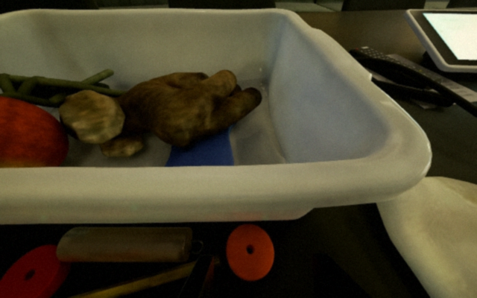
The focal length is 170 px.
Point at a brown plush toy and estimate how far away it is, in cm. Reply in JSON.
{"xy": [208, 103], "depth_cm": 15.1}
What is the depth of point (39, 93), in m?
0.186
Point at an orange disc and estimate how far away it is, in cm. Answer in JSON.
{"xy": [262, 246], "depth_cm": 12.1}
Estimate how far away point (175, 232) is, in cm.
11.7
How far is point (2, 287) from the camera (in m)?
0.105
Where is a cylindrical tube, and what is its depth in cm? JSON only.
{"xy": [148, 248], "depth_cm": 11.1}
